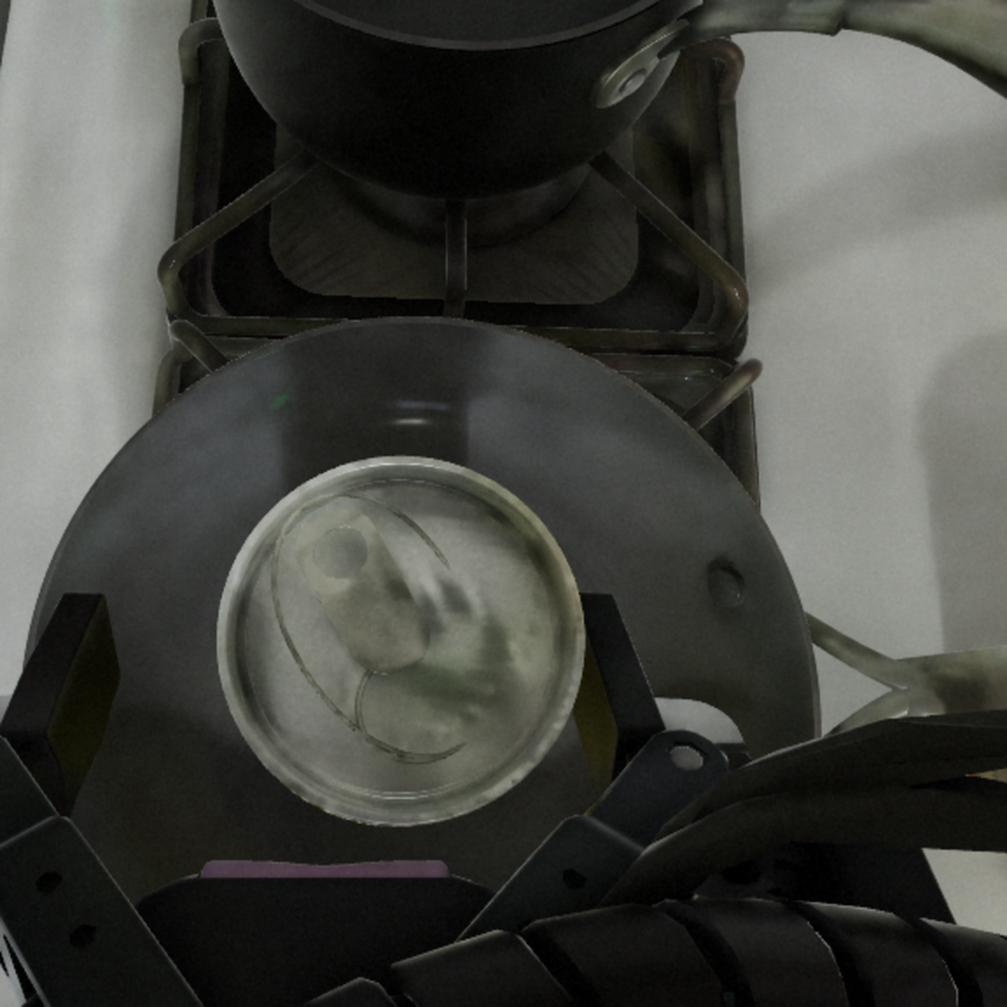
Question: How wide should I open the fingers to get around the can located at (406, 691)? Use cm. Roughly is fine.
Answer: The can located at (406, 691): about 5 centimeters.

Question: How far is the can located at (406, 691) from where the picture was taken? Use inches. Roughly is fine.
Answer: Maybe 5 inches.

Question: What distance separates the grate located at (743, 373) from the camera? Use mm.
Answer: Approximately 306 millimeters.

